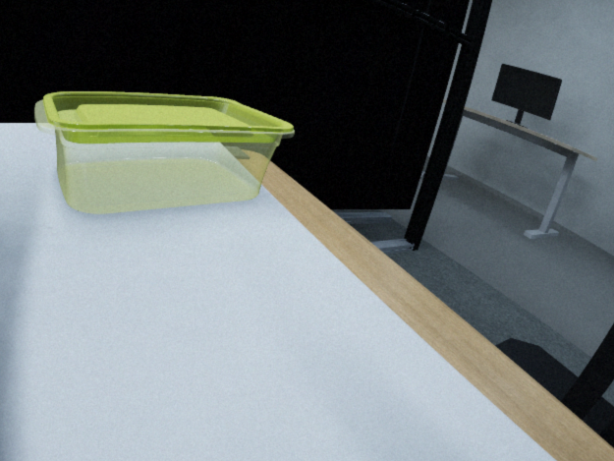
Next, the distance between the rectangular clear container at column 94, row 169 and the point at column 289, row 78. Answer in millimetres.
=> 1101 millimeters
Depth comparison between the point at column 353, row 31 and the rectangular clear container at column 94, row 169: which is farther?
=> the point at column 353, row 31
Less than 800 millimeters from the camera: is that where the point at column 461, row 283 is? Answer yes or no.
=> no
